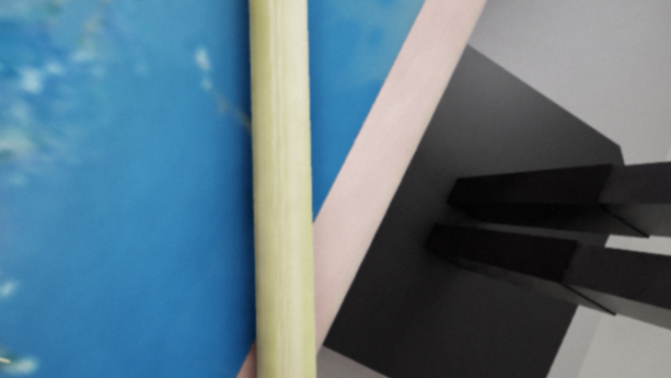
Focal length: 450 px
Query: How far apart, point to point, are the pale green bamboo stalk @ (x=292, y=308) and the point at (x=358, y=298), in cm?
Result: Around 65.0 cm
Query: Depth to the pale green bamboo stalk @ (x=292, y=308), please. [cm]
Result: Around 15.7 cm
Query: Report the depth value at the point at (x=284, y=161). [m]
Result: Around 0.157 m
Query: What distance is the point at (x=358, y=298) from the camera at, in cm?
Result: Around 78.7 cm
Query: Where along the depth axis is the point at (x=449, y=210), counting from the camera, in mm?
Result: Around 828 mm
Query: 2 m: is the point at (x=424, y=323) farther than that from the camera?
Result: No
